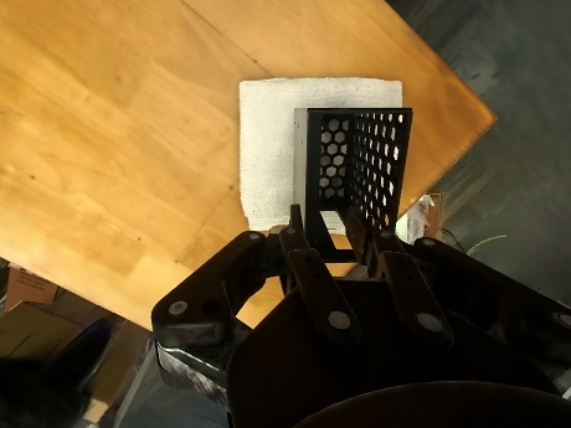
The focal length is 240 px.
Could you estimate how far the black open-top container @ (310, 186) is from the camera? Tell me briefly. Somewhere near 18.7 cm.
distance from camera to pixel (262, 68)? Tell me briefly. Roughly 26.6 cm from the viewpoint.
Pixel (426, 155) closer than pixel (384, 120)? No
Which is nearer in depth, pixel (361, 49) or pixel (67, 159)? Tell me briefly. Pixel (361, 49) sits closer.
Quick check: how far is the black open-top container @ (310, 186) from pixel (447, 101)? Tell me briefly. roughly 25.3 cm
